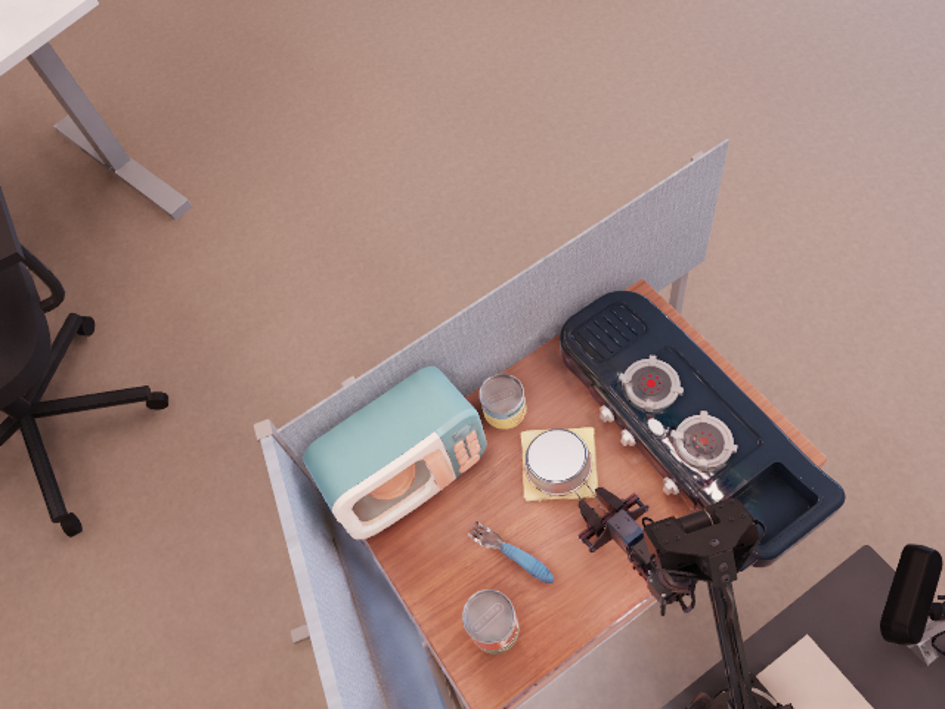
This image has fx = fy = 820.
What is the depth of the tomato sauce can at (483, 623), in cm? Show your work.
True size ≈ 6.5 cm
Edges: (465, 630), (515, 613)
Size in the image = √((515 − 465)² + (630 − 613)²) = 53 px
Depth = focal length × true size / size in the image = 820 × 6.5 / 53 = 100.6 cm
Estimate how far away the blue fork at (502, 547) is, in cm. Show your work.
True size ≈ 13.4 cm
Edges: (471, 528), (553, 578)
Size in the image = √((553 − 471)² + (578 − 528)²) = 96 px
Depth = focal length × true size / size in the image = 820 × 13.4 / 96 = 114.5 cm
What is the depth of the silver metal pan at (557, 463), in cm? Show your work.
True size ≈ 9.3 cm
Edges: (525, 459), (591, 465)
Size in the image = √((591 − 525)² + (465 − 459)²) = 66 px
Depth = focal length × true size / size in the image = 820 × 9.3 / 66 = 115.5 cm
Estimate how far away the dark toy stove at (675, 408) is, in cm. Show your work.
True size ≈ 44.9 cm
Edges: (580, 310), (802, 540)
Size in the image = √((802 − 580)² + (540 − 310)²) = 320 px
Depth = focal length × true size / size in the image = 820 × 44.9 / 320 = 115.1 cm
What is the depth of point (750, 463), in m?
1.107
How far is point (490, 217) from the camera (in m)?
2.342
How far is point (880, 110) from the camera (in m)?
2.356
